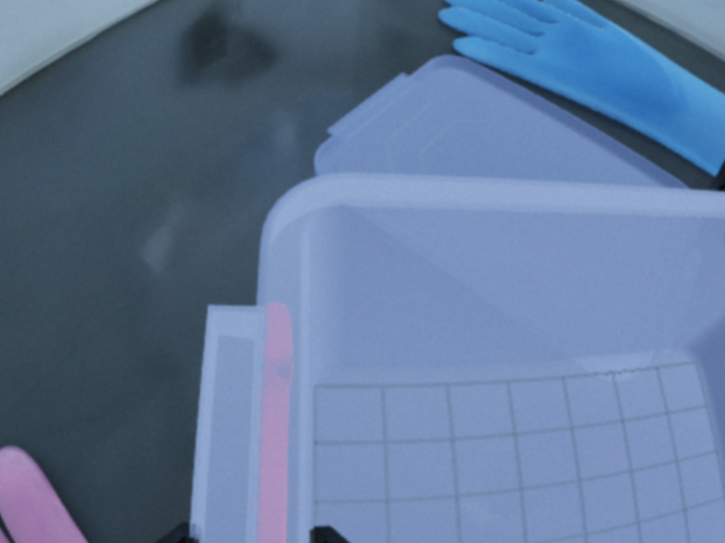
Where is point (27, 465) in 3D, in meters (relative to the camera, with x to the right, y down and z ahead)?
(-0.127, 0.080, 0.175)

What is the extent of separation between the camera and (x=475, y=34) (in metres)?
0.363

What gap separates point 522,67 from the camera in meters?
0.339

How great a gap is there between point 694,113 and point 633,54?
0.066 metres

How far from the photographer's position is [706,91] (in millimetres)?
364

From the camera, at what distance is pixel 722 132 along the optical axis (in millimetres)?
336

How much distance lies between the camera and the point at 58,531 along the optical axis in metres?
0.161

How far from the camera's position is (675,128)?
1.079 ft

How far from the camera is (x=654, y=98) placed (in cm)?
33.6

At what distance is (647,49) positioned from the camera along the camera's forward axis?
38.1 cm

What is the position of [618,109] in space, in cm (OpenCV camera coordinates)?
(17.6, -10.4, 32.9)
